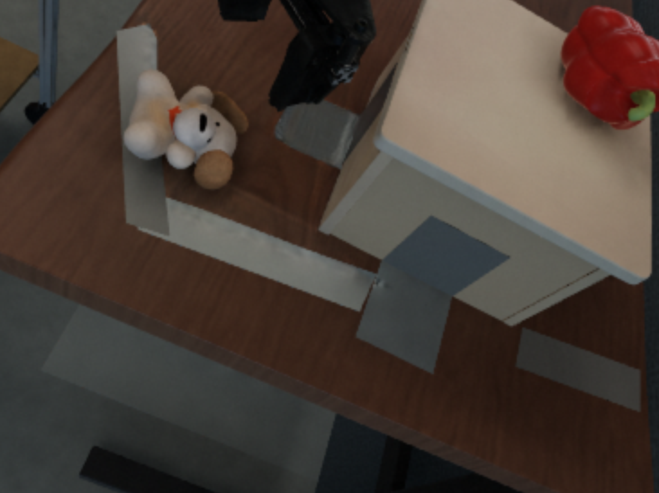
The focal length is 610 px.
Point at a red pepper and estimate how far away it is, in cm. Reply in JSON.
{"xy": [614, 71], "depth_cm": 30.7}
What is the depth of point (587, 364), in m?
0.38
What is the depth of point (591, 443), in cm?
35.4
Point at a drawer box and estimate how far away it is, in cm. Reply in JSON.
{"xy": [460, 101], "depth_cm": 29.9}
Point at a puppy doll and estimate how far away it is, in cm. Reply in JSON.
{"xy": [188, 132], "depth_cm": 31.1}
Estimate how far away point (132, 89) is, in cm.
35.2
